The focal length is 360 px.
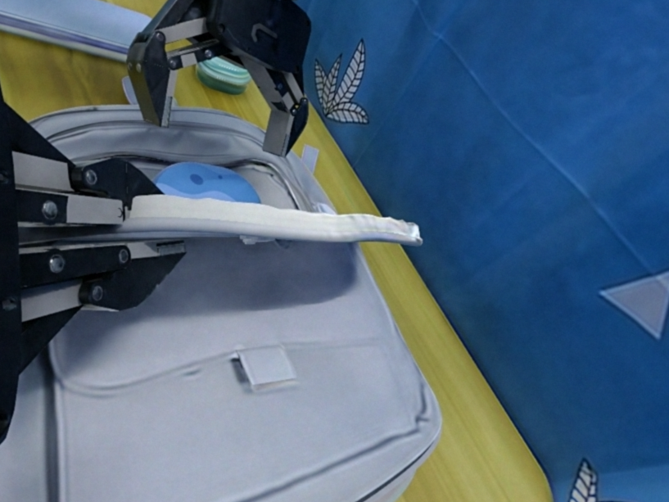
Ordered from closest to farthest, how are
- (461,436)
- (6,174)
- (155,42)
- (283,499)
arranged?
(6,174) < (283,499) < (155,42) < (461,436)

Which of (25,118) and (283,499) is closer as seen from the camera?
(283,499)

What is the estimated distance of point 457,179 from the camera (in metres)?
0.438

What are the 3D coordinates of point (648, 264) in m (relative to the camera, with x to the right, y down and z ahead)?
(0.262, 0.011, 0.308)

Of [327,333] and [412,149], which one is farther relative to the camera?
[412,149]

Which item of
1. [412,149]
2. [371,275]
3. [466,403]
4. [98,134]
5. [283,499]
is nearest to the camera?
[283,499]

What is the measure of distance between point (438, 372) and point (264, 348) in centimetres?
28.2

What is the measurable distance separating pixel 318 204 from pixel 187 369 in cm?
25.4

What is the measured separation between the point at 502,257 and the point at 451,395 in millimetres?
166

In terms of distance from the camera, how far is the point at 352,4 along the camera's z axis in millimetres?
491

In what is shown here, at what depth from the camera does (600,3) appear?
29.9 cm

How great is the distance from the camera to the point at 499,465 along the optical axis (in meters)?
0.400

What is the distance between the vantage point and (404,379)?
10.27 inches

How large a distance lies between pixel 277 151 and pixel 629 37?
0.304 metres

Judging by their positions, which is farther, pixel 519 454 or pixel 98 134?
pixel 519 454

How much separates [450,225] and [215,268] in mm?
318

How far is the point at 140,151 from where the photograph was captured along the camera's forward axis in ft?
1.132

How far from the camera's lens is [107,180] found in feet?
0.372

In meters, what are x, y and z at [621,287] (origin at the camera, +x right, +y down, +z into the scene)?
(0.254, 0.031, 0.327)

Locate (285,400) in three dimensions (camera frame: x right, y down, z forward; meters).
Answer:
(-0.028, 0.084, 0.208)

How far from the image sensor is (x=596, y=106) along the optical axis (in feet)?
1.035

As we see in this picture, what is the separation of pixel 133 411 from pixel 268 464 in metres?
0.072

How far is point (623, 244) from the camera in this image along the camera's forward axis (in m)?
0.312
